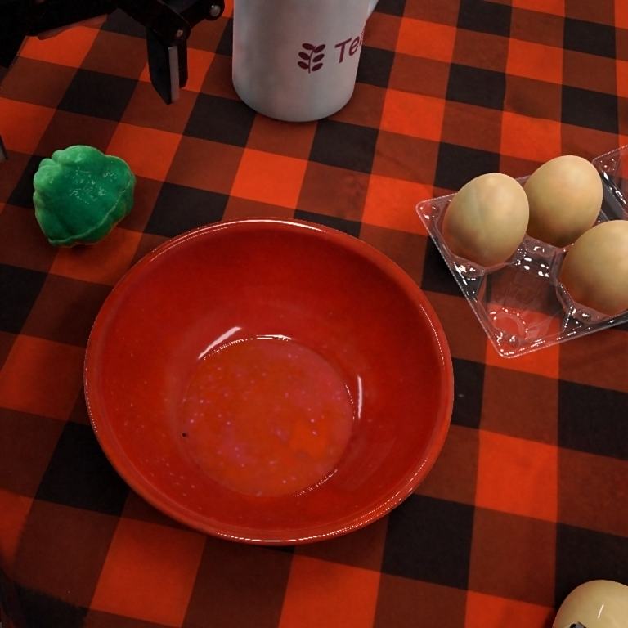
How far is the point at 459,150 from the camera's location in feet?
1.65

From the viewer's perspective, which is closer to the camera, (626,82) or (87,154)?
(87,154)

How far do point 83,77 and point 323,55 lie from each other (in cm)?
16.3

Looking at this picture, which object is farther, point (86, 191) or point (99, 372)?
point (86, 191)

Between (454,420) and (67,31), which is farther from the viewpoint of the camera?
(67,31)

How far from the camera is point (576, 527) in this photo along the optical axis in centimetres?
37.3

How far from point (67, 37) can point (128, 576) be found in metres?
0.36

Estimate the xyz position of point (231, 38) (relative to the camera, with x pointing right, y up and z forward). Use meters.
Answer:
(-0.058, 0.194, 0.540)

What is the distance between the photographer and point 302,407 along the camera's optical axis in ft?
1.28

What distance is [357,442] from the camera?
38.0 cm

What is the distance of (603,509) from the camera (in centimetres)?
37.9

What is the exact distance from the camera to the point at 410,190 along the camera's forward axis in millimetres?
480

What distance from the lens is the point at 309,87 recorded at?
18.72 inches

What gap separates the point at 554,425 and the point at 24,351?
0.906 ft

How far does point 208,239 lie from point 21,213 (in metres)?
0.13

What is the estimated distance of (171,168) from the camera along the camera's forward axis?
469 millimetres

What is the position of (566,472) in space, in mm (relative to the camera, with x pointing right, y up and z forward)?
(127, -80, 388)

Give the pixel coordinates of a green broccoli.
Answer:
(104, 190)

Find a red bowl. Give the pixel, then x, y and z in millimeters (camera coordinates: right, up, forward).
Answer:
(254, 370), at (-31, -29, 398)

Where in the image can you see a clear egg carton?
(513, 310)
